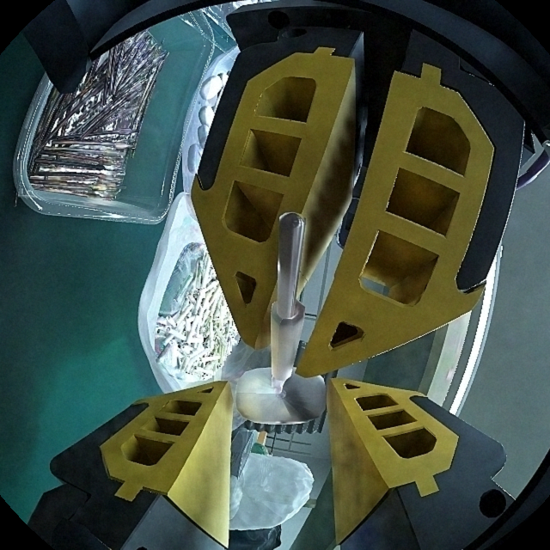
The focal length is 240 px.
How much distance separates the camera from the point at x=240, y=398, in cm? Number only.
8.0
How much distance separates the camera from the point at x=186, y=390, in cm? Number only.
7.2
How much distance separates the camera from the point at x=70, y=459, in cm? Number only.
2.5
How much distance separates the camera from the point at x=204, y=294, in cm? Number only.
26.6
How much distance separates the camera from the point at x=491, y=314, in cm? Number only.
80.3
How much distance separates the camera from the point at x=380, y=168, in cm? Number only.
3.3
